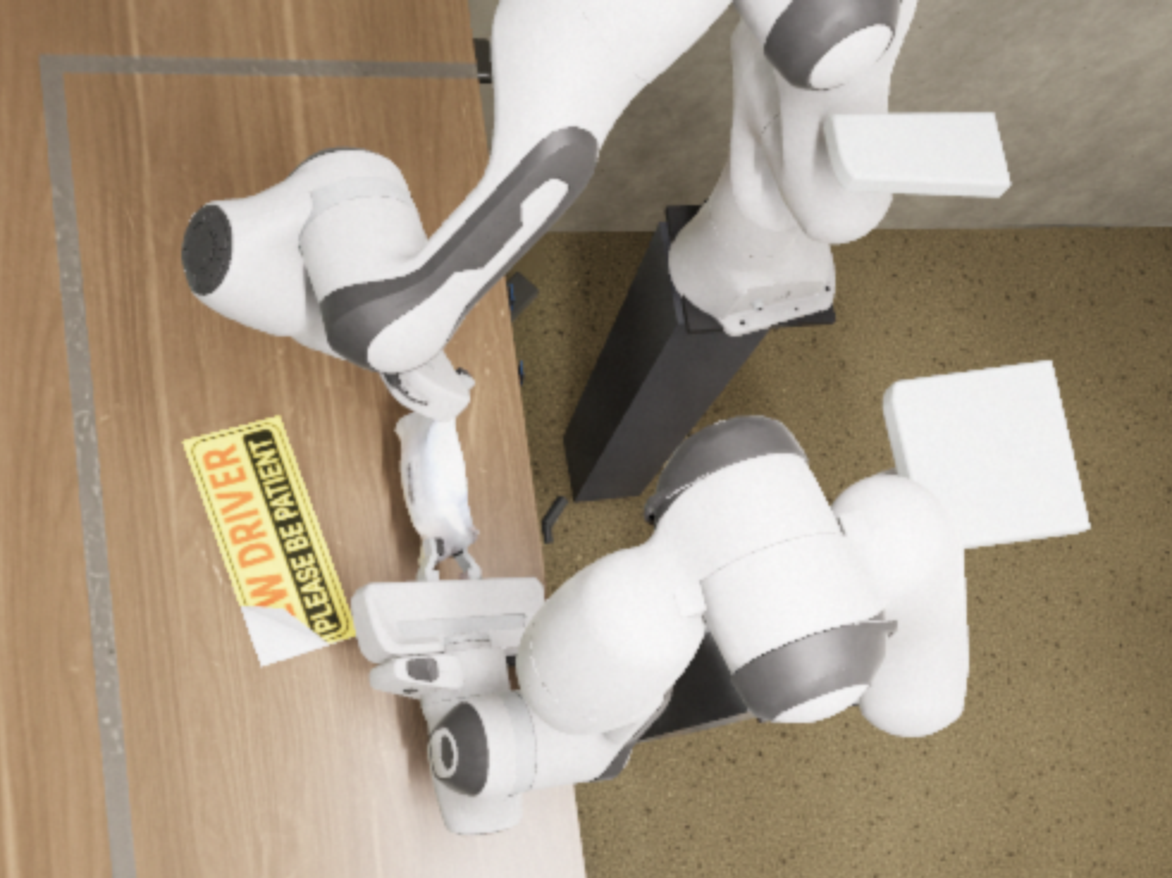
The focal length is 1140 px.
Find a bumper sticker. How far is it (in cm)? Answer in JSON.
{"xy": [235, 471], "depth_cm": 126.5}
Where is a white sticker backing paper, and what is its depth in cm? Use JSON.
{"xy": [263, 633], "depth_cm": 124.3}
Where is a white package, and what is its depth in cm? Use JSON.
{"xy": [423, 447], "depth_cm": 115.0}
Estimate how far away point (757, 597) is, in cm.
73.8
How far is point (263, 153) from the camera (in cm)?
134.7
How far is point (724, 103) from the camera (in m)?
2.034
